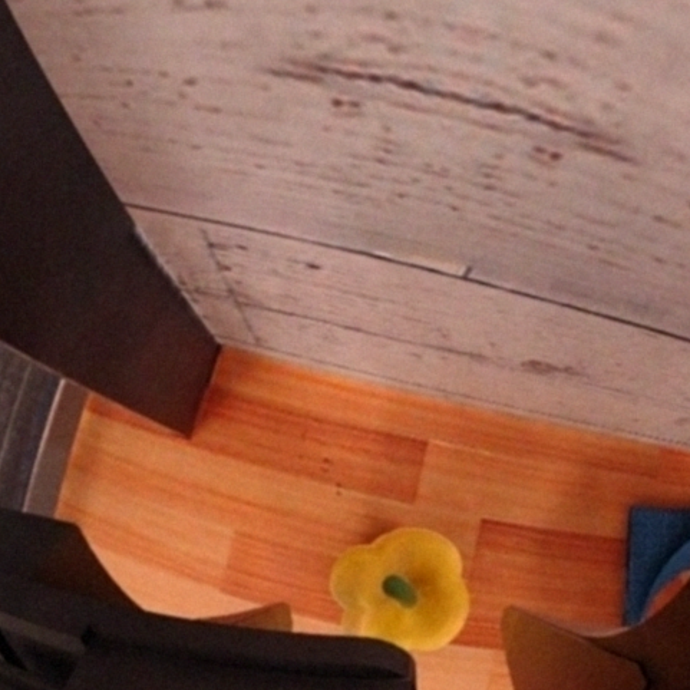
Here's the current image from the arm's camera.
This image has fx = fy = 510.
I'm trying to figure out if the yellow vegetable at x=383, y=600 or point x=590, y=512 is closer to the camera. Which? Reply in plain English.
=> The closer one is the yellow vegetable at x=383, y=600.
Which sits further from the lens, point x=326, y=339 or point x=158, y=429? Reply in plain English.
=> Point x=158, y=429 is further away.
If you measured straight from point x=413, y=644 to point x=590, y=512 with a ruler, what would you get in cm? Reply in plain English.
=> It's about 11.5 centimetres.
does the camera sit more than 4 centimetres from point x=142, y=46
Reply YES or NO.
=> YES.
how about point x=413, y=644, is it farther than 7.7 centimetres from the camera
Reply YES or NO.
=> YES.
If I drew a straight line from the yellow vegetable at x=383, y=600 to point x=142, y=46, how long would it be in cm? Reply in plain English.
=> 16.1 centimetres or so.
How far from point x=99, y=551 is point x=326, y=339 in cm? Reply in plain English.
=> 15.0 centimetres or so.
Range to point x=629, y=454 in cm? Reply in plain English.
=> The camera is 21.8 centimetres from point x=629, y=454.
